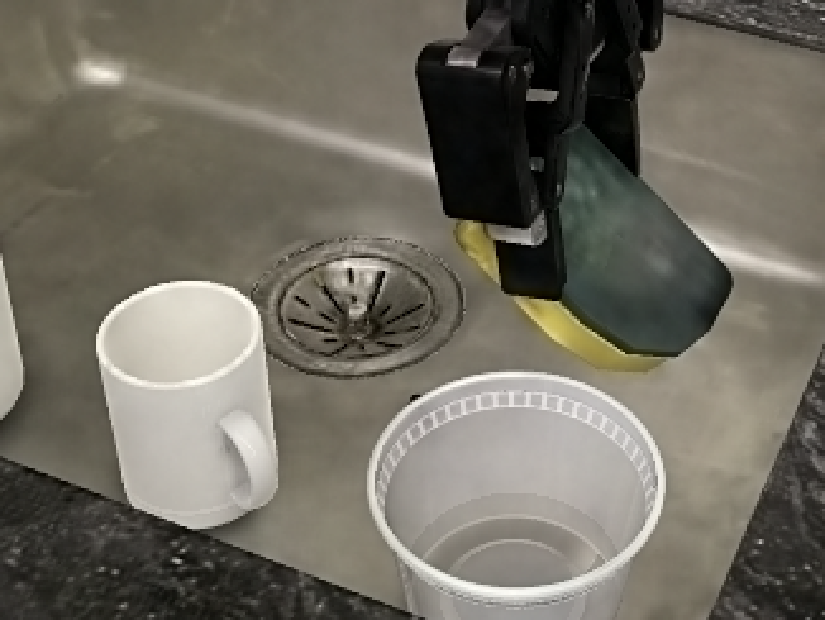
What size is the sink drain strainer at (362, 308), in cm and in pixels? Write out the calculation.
Real size ≈ 8.1 cm
Edge pixels: (281, 308), (432, 308)
Size in pixels = 432 - 281 = 151 px
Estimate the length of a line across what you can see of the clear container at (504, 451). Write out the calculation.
Real size ≈ 11.5 cm
Edge pixels: (372, 450), (637, 552)
Size in pixels = √((637 - 372)² + (552 - 450)²) = 284 px
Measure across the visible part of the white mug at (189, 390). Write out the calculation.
Real size ≈ 10.8 cm
Edge pixels: (168, 283), (216, 526)
Size in pixels = √((216 - 168)² + (526 - 283)²) = 248 px
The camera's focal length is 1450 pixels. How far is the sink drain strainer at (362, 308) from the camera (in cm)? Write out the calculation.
Depth = focal length · real size / size in pixels = 1450 · 8.1 / 151 = 77.8 cm
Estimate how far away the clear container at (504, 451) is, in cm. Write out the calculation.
Depth = focal length · real size / size in pixels = 1450 · 11.5 / 284 = 58.7 cm
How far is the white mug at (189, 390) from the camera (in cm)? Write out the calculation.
Depth = focal length · real size / size in pixels = 1450 · 10.8 / 248 = 63.1 cm
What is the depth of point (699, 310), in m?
0.516
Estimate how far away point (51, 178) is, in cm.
83.9
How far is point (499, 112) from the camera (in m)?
0.406
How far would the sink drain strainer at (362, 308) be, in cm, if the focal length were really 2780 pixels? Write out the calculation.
Depth = focal length · real size / size in pixels = 2780 · 8.1 / 151 = 149.1 cm
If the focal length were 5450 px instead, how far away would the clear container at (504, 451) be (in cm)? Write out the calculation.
Depth = focal length · real size / size in pixels = 5450 · 11.5 / 284 = 220.7 cm
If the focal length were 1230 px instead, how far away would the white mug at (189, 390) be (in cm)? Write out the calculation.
Depth = focal length · real size / size in pixels = 1230 · 10.8 / 248 = 53.6 cm
